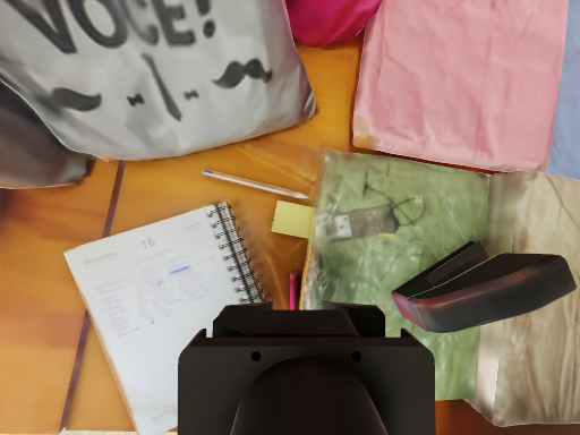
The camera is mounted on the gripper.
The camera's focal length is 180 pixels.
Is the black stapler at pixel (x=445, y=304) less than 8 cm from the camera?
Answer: Nope.
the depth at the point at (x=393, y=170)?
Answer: Roughly 22.3 cm.
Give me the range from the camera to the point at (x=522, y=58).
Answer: Roughly 22.3 cm.
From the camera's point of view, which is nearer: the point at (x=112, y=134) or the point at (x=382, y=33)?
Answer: The point at (x=112, y=134).
